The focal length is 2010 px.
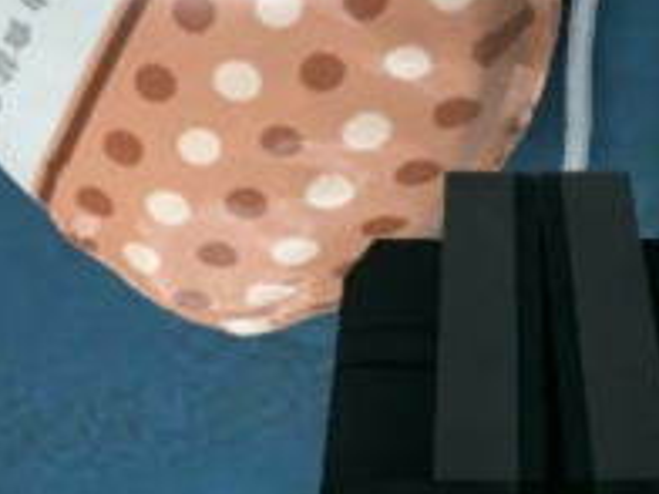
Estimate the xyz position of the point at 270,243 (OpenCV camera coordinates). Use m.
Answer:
(-0.010, -0.001, 0.343)

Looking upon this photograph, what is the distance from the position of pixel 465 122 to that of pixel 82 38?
6.4 cm

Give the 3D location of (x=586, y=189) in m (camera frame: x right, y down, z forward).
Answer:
(0.018, -0.004, 0.143)

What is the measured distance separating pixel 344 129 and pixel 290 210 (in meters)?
0.019

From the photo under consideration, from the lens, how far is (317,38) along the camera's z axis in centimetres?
32.0

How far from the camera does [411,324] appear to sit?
13.7 centimetres

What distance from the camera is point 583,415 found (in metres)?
0.122

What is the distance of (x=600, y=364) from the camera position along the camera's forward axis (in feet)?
0.413

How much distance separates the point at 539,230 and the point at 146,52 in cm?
18.8

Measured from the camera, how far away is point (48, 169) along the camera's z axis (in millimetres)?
342

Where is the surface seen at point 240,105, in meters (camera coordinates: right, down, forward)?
(-0.014, -0.023, 0.326)

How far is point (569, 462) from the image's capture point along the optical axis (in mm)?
118

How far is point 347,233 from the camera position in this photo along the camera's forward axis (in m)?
0.345

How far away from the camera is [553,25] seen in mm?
341

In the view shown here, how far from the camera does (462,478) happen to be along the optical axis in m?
0.117
